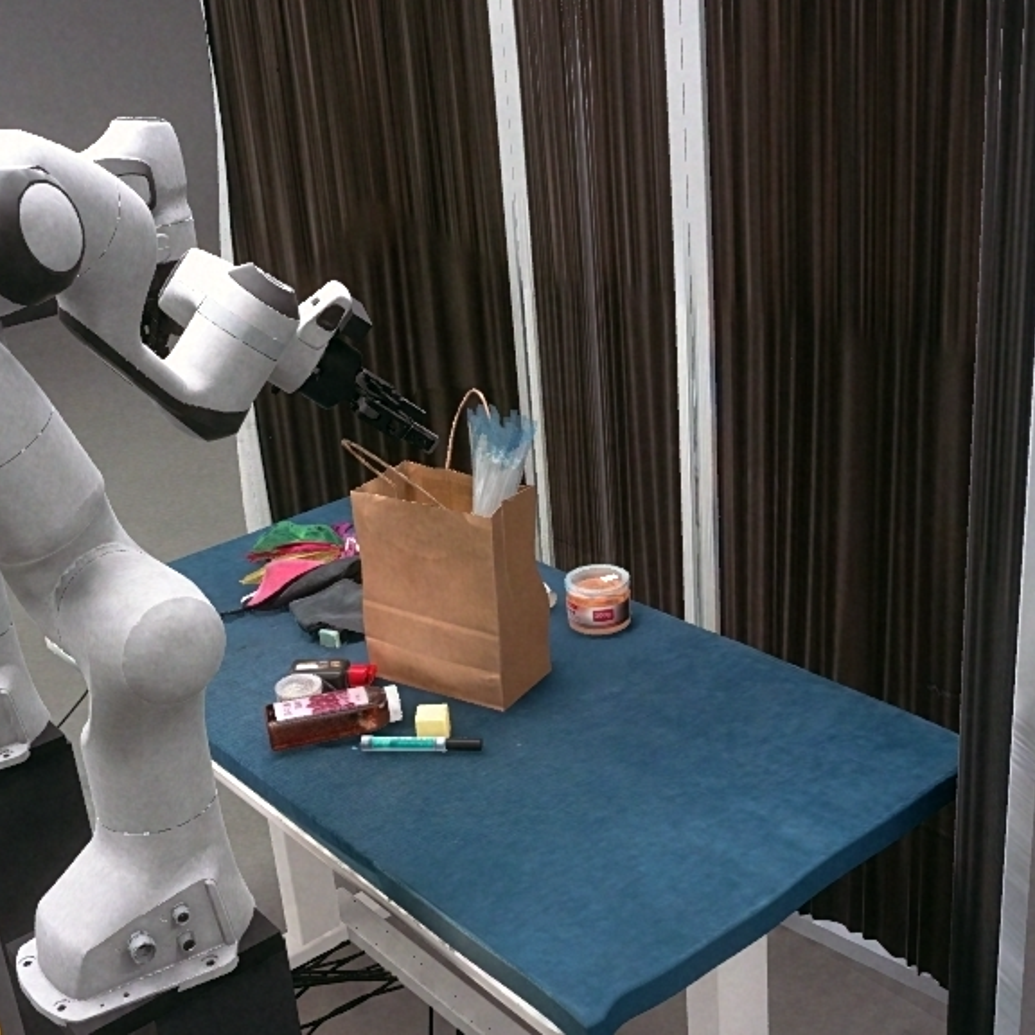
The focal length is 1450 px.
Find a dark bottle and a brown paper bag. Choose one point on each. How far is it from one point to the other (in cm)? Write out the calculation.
Dark bottle: at (288, 723), depth ~ 166.3 cm
Brown paper bag: at (417, 536), depth ~ 169.2 cm
Difference in the image plane ~ 26.1 cm
Depth difference = 169.2 - 166.3 = 2.9 cm
Total distance = sqrt(difference in the image plane**2 + depth difference**2) = sqrt(26.1**2 + 2.9**2) = 26.3 cm
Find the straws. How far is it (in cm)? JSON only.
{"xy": [507, 468], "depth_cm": 163.5}
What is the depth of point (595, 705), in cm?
170.4
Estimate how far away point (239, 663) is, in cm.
189.0
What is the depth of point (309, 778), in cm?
161.8
